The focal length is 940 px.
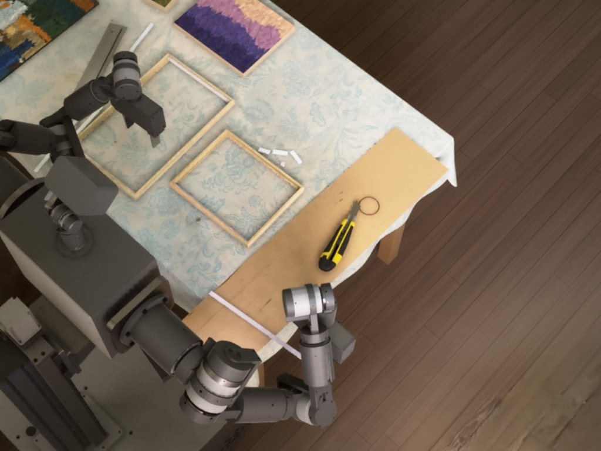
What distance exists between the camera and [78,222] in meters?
1.74

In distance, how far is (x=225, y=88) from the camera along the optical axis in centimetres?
260.2

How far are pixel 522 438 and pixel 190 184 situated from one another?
135.3 cm

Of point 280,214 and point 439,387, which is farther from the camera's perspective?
point 439,387

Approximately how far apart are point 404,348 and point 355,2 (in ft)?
4.76

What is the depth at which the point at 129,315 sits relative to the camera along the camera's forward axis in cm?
182.1

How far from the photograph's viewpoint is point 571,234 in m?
3.28

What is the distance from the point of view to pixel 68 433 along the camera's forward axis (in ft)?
7.88

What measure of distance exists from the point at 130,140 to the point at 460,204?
51.80 inches

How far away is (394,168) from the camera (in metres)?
2.49

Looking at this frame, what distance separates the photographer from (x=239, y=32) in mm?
2664

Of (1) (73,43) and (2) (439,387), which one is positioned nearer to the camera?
(1) (73,43)

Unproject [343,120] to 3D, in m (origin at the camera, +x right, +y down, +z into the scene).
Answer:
(0.117, -0.289, 2.563)

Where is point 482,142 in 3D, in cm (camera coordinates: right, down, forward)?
(67.1, -30.4, 344.6)

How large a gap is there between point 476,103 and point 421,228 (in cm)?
58.1

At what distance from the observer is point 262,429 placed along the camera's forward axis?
2.95m
